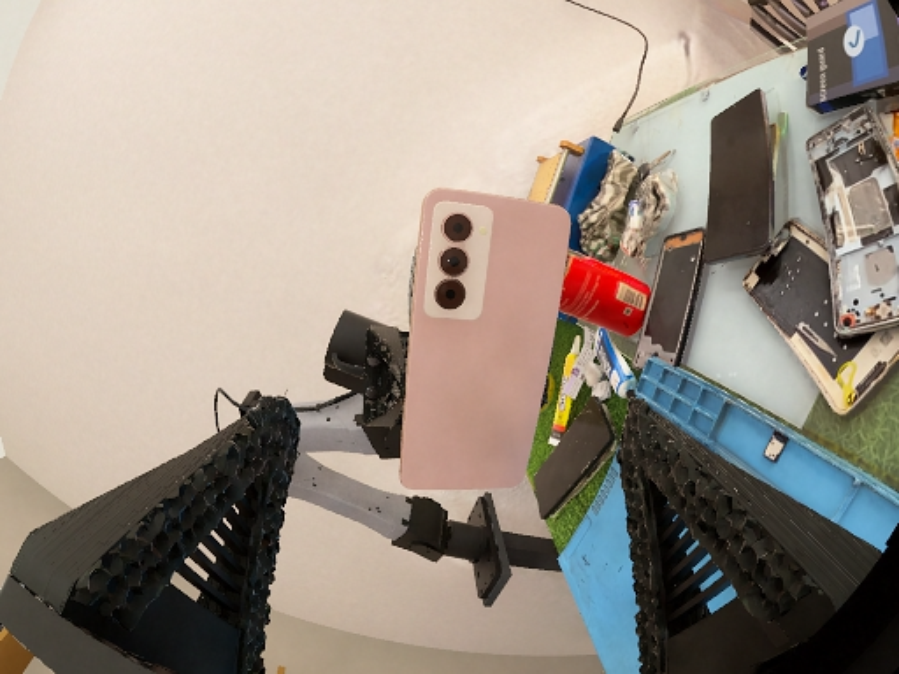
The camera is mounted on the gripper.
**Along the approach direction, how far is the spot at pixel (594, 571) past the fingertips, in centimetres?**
6.9 centimetres

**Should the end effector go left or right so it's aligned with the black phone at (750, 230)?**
Right

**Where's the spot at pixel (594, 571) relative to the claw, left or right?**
Right

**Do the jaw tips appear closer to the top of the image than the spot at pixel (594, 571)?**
Yes

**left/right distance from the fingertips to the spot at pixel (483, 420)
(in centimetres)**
Right by 1.4 centimetres

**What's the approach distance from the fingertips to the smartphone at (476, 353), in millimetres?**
82 millimetres

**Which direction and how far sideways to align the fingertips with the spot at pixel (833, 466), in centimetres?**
Right by 21.3 centimetres

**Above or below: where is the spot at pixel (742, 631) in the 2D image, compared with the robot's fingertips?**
Below

